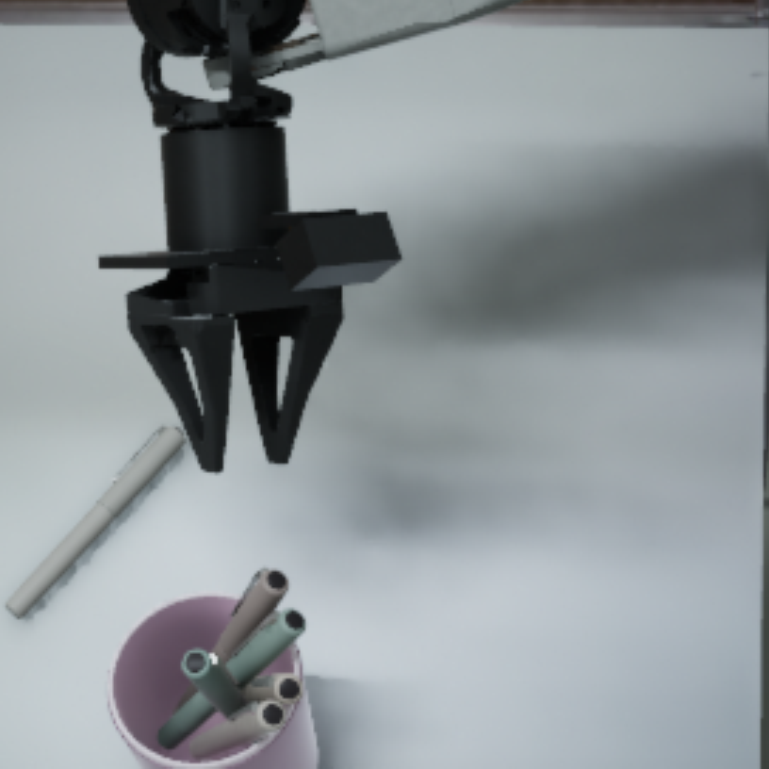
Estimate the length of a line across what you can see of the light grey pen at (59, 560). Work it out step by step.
Actual size ~ 7.7 cm
Edge pixels: (11, 612), (107, 509)
Apparent size = sqrt((107 - 11)**2 + (612 - 509)**2) = 141 px
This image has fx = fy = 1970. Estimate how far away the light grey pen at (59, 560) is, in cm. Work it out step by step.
Depth = focal length * actual size / apparent size = 1970 * 7.7 / 141 = 107.6 cm
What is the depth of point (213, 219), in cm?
87.3
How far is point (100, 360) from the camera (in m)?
1.156
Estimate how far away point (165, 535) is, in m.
1.076
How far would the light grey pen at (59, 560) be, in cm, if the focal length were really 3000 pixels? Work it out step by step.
Depth = focal length * actual size / apparent size = 3000 * 7.7 / 141 = 163.8 cm
